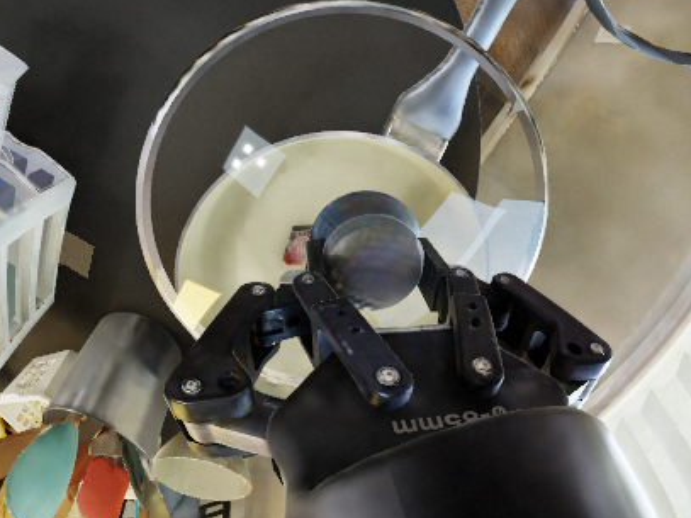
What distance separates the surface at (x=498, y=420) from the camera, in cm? Somewhere near 4.1 cm.
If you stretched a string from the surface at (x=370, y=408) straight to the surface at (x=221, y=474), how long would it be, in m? The distance is about 0.533 m.
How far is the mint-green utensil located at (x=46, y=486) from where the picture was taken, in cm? It's about 11.9 cm away.
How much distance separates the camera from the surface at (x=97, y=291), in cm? Roughly 32.0 cm from the viewpoint.
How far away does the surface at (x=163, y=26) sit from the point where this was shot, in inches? Somewhere near 8.3 in.
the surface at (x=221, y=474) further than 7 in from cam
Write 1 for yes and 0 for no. 1
